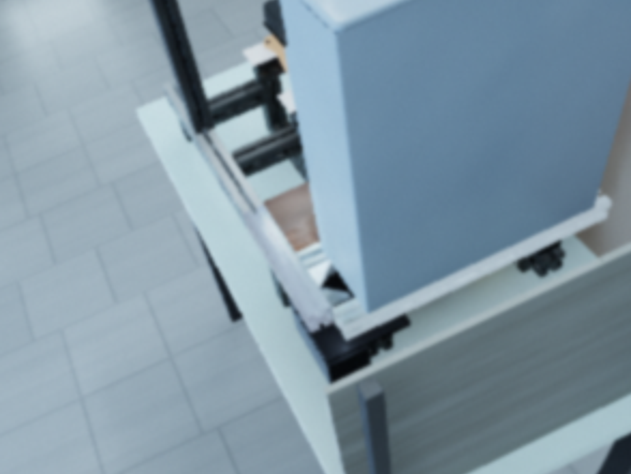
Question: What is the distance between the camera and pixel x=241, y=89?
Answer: 1376mm

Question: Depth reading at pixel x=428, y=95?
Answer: 750mm

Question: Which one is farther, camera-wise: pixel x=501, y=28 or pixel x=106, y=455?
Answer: pixel x=106, y=455

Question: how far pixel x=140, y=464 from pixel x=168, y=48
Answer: 1179mm

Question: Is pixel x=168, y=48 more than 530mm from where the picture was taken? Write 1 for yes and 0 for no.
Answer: 1

